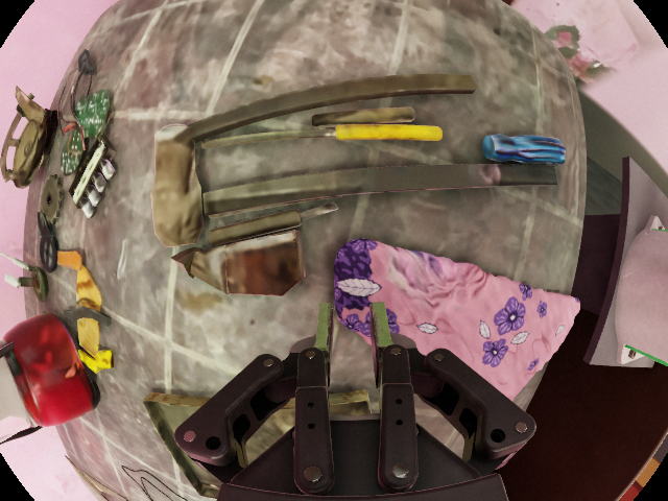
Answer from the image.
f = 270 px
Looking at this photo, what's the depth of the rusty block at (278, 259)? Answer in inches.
Approximately 6.7 in
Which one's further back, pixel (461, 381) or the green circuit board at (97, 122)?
The green circuit board at (97, 122)
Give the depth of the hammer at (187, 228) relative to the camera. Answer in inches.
Approximately 6.5 in
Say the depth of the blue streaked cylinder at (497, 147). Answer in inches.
Approximately 6.2 in
